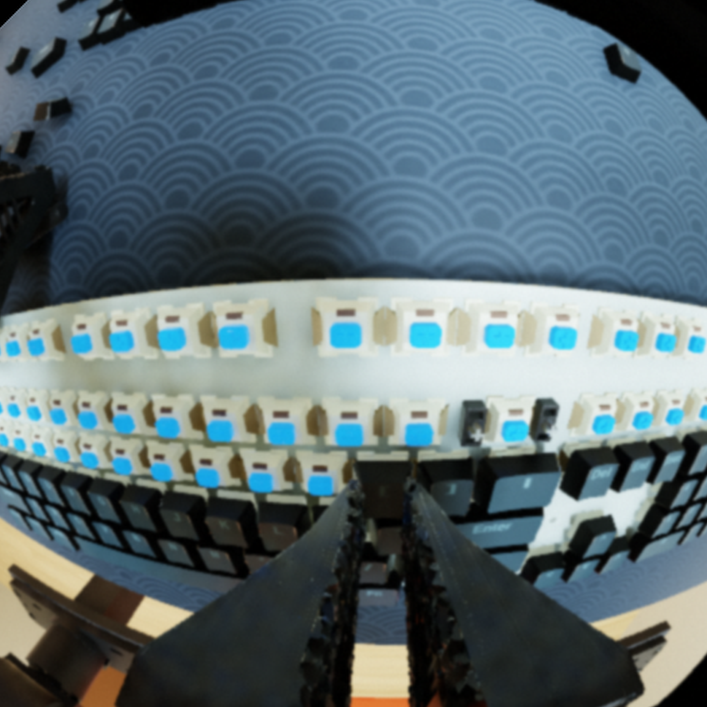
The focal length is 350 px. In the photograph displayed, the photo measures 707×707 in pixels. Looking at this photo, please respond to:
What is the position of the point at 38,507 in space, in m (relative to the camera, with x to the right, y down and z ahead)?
(-0.162, 0.075, 0.113)

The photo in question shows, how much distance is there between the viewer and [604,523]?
0.101 meters

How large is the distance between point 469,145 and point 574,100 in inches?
2.40

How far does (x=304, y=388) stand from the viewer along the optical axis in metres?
0.096

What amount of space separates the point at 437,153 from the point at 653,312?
0.306 ft

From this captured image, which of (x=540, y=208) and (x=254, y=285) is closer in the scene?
(x=254, y=285)

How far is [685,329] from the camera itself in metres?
0.078

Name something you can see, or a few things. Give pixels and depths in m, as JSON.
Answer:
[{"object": "wide black keycap", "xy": [507, 483], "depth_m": 0.087}]

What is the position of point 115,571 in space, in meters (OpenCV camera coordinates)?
(-0.161, 0.141, 0.160)

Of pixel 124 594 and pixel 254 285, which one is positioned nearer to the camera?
pixel 254 285

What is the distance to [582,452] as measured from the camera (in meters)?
0.092

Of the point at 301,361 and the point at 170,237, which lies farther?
the point at 170,237

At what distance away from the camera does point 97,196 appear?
118 mm

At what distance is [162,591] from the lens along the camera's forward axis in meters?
0.159

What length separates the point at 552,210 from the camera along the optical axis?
0.111m

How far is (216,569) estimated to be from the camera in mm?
110

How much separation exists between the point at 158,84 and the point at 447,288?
15.7cm

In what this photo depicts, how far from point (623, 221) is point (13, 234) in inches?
10.27
